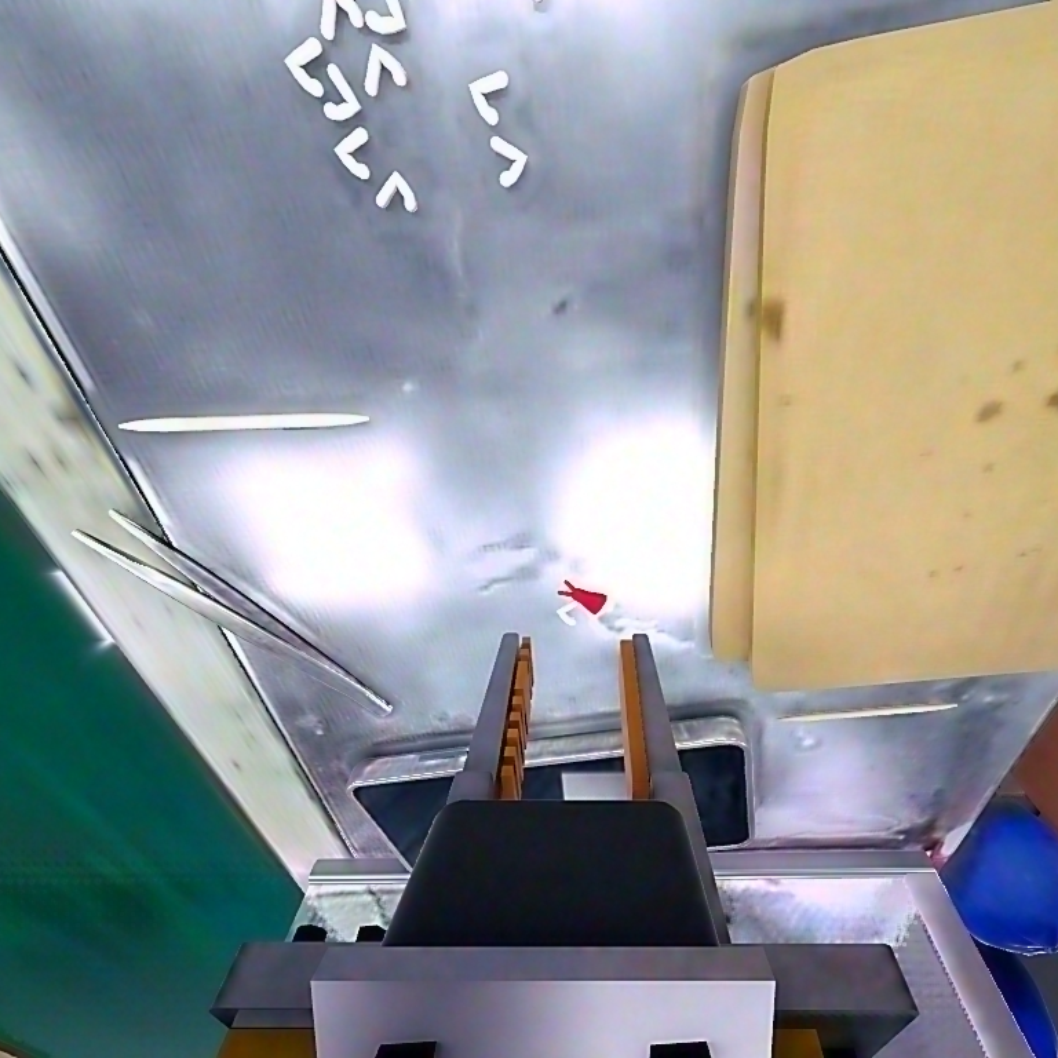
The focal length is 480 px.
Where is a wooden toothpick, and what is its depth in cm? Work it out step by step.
Pixel: (280, 423)
Edges: (118, 426), (370, 418)
Size in the image = √((370 − 118)² + (426 − 418)²) = 252 px
Actual size ≈ 6.7 cm
Distance from the camera = focal length × actual size ÷ size in the image = 480 × 6.7 ÷ 252 = 12.8 cm
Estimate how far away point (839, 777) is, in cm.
21.1
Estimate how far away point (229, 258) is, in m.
0.109
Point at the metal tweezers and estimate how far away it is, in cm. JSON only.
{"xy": [272, 630], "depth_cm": 16.6}
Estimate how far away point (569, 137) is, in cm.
9.7
